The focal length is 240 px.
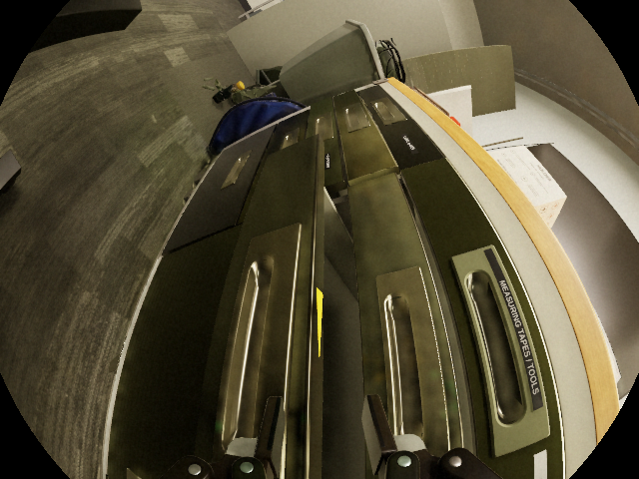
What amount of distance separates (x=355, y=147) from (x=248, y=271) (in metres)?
0.357

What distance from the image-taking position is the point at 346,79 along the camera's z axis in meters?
0.845

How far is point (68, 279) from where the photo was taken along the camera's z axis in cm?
37.8

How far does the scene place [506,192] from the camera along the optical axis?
0.244 m

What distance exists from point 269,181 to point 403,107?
1.480 feet

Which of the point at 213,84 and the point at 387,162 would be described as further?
the point at 213,84

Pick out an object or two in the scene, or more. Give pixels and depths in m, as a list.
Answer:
- drawer (360,164): 0.397 m

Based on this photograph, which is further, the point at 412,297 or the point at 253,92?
the point at 253,92

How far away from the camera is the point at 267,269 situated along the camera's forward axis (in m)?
0.191

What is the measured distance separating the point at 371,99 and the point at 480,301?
2.165ft

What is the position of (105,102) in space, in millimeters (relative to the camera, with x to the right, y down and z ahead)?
(-802, -514, 525)

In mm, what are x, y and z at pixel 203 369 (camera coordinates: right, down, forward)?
(-159, 178, 266)

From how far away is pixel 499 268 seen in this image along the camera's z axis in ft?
0.625

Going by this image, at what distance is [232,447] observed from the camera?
0.211ft

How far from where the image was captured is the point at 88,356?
36.6 centimetres

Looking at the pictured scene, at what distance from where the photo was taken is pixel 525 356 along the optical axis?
5.13 inches

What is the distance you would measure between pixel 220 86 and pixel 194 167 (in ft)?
2.572

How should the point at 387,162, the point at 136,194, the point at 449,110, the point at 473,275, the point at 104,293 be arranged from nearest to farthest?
the point at 473,275 → the point at 387,162 → the point at 104,293 → the point at 136,194 → the point at 449,110
